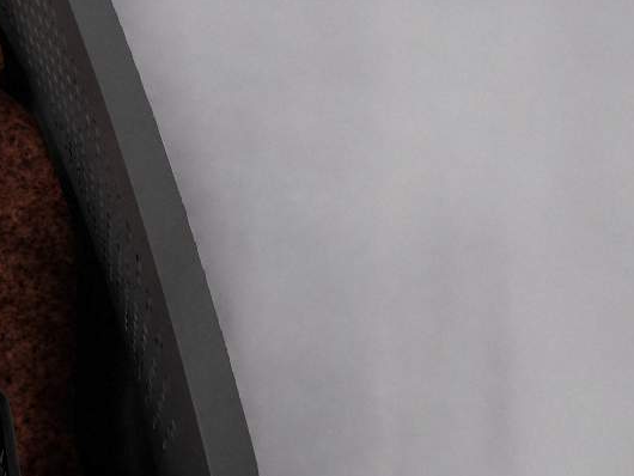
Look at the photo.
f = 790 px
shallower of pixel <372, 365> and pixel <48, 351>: pixel <48, 351>
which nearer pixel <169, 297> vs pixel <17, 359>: pixel <169, 297>
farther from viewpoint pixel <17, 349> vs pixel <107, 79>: pixel <17, 349>
